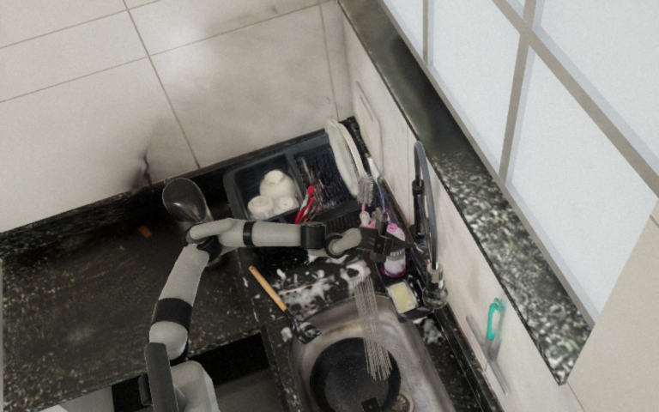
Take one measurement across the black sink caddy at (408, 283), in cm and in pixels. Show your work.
True size ≈ 11.4 cm
Edges: (387, 294), (421, 278)
Size in pixels = √((421 − 387)² + (294 − 278)²) = 38 px
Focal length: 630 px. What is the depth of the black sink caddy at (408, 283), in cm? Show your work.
Distance = focal length × true size ÷ size in pixels = 630 × 11.4 ÷ 38 = 189.0 cm
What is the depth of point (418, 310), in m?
1.82
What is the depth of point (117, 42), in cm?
171.1
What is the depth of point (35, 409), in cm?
186.3
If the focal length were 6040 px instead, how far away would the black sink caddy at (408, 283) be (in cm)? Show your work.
Distance = focal length × true size ÷ size in pixels = 6040 × 11.4 ÷ 38 = 1812.0 cm
